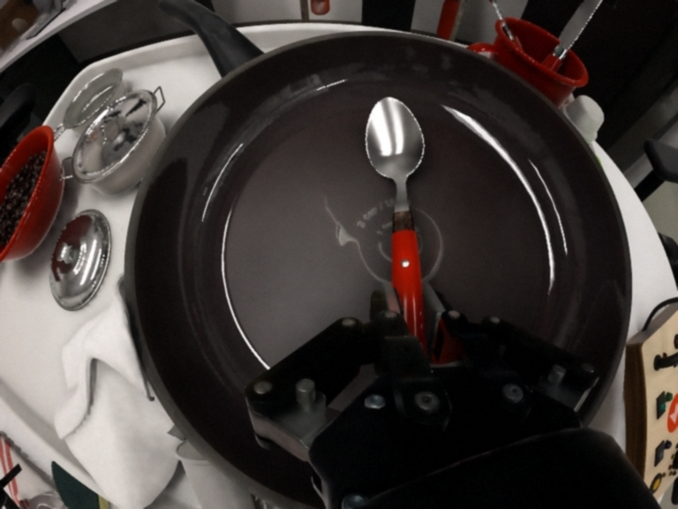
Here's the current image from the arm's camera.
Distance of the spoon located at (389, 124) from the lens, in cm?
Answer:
19.8 cm
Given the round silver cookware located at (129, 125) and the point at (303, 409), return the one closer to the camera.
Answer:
the point at (303, 409)
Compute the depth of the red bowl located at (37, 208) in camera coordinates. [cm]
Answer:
16.1 cm
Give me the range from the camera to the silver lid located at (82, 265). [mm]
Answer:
176 mm
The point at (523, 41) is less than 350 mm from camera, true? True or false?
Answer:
true
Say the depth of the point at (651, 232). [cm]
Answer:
19.5 cm
